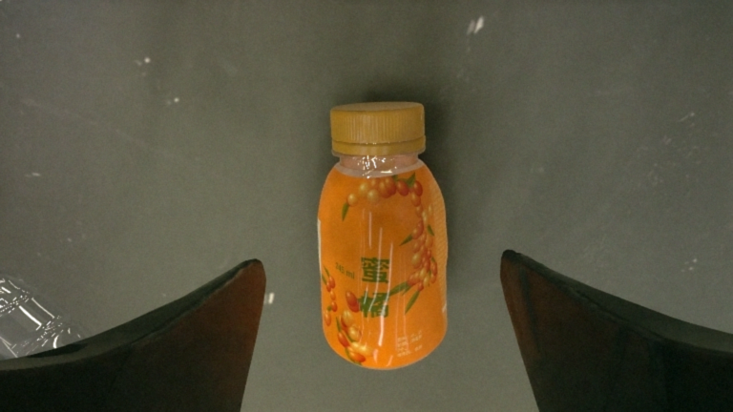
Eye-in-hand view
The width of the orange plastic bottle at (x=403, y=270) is 6 centimeters.
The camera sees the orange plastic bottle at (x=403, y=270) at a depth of 16 centimeters.
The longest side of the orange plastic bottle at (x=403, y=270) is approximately 10 centimeters.
